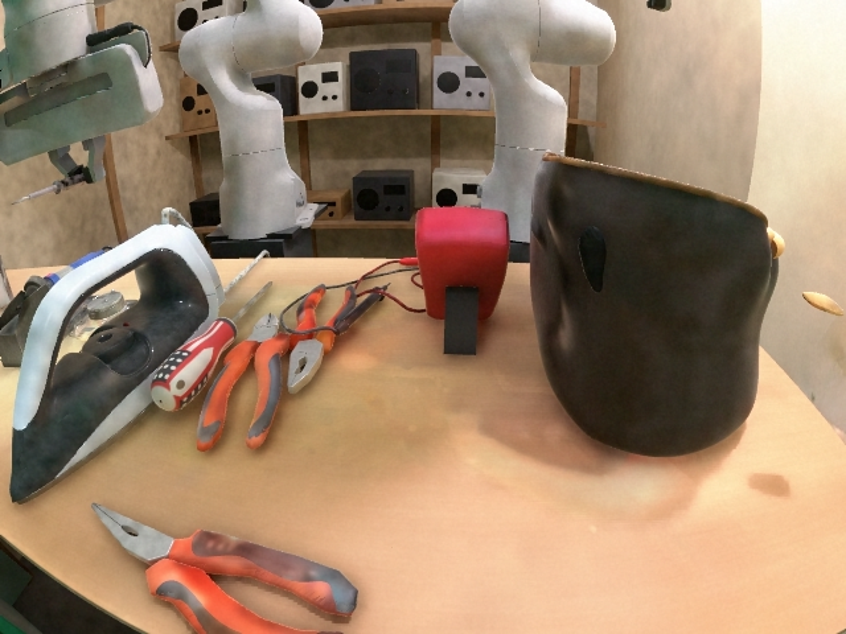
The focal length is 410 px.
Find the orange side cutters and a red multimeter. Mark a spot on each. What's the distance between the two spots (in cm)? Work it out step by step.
Orange side cutters: pixel (214, 400), depth: about 26.0 cm
Red multimeter: pixel (469, 260), depth: about 29.8 cm
Difference across the image: about 20.8 cm
Depth difference = 29.8 - 26.0 = 3.8 cm
Straight-line distance = sqrt(difference across the image^2 + depth difference^2) = sqrt(20.8^2 + 3.8^2) = 21.1 cm
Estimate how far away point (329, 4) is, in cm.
121.5
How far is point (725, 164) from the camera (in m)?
0.581
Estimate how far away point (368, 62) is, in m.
1.345
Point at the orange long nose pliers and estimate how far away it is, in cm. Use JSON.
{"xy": [185, 573], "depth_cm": 14.6}
